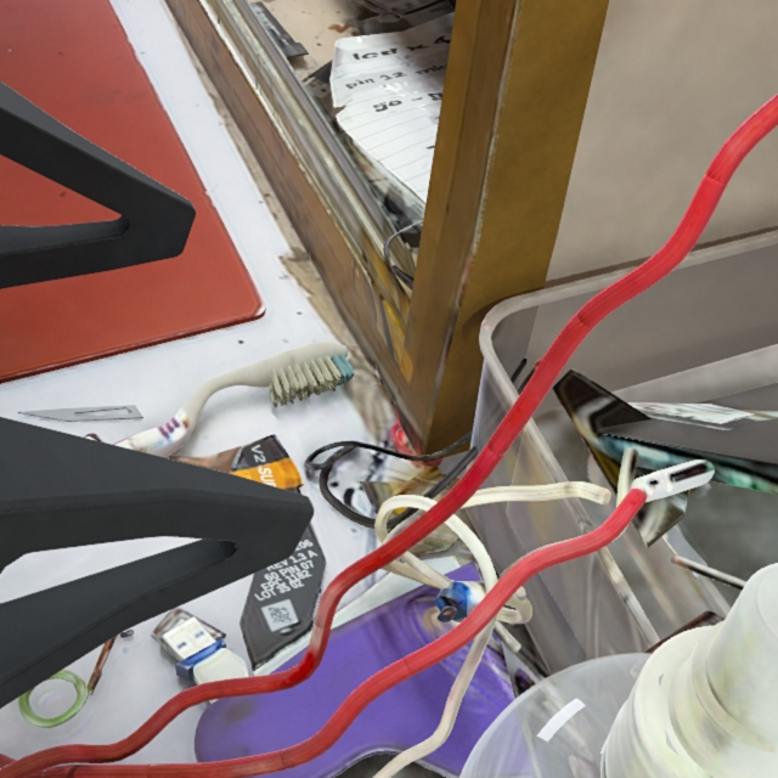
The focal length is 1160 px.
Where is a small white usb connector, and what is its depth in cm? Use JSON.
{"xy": [182, 644], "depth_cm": 33.8}
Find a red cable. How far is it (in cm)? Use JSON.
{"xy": [310, 751], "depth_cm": 25.5}
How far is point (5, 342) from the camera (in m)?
0.419
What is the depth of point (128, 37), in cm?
55.9
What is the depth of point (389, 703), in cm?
32.6
